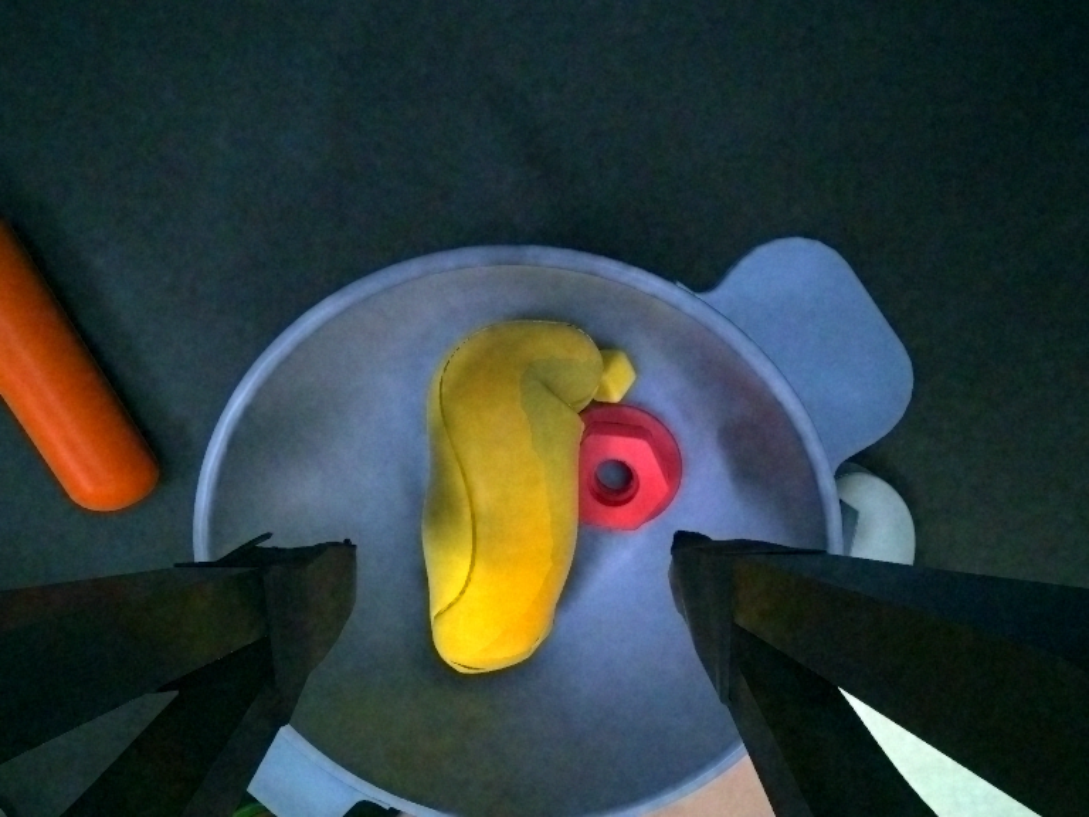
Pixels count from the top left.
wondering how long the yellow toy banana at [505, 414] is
Based on the photo, the length of the yellow toy banana at [505, 414] is estimated at 8 centimetres.
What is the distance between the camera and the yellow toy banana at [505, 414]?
Measured from the camera, the yellow toy banana at [505, 414] is 11 centimetres away.
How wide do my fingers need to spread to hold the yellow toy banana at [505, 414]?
The yellow toy banana at [505, 414] is roughly 3 centimetres across.
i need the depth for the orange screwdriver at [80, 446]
The camera is separated from the orange screwdriver at [80, 446] by 13 centimetres.
